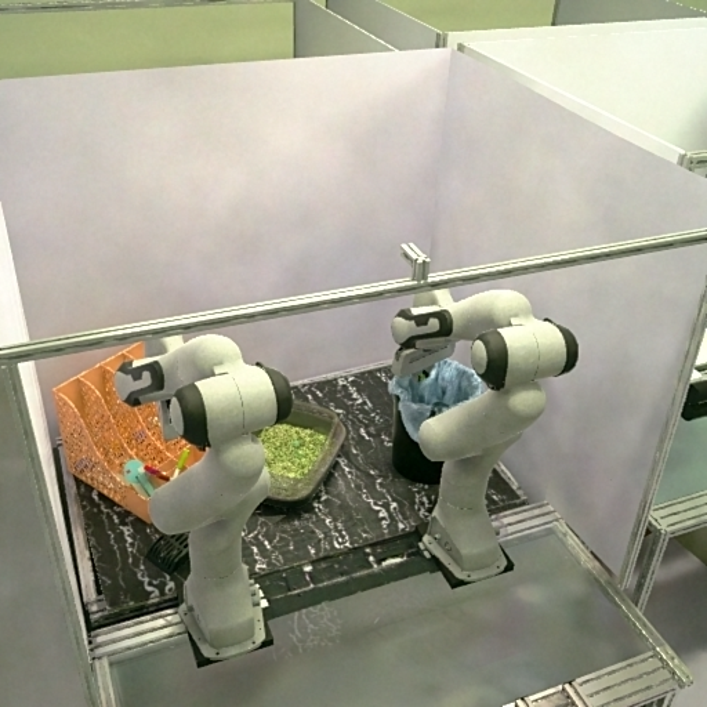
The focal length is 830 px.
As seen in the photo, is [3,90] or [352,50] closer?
[3,90]

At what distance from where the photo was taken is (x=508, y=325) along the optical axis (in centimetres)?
167.4

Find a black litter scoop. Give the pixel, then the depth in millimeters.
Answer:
(182, 557), 1994 millimeters

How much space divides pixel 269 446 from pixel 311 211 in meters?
0.68

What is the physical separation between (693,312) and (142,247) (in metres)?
1.39

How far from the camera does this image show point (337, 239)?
2.47 m

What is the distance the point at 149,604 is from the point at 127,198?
1012 millimetres

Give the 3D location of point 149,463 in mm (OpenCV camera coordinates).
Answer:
(-563, 303, 2299)

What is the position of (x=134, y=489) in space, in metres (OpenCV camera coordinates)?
(-0.561, 0.348, 2.131)

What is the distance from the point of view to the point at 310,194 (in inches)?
92.50

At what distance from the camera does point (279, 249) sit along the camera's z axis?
240.5 centimetres

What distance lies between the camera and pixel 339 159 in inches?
91.67

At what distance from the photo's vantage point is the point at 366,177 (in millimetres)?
2394

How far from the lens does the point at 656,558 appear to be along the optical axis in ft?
7.30

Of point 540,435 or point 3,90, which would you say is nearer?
point 3,90

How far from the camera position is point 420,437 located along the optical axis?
1.88 m

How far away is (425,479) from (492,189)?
0.80 metres

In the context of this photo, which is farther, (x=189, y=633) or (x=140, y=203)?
(x=140, y=203)
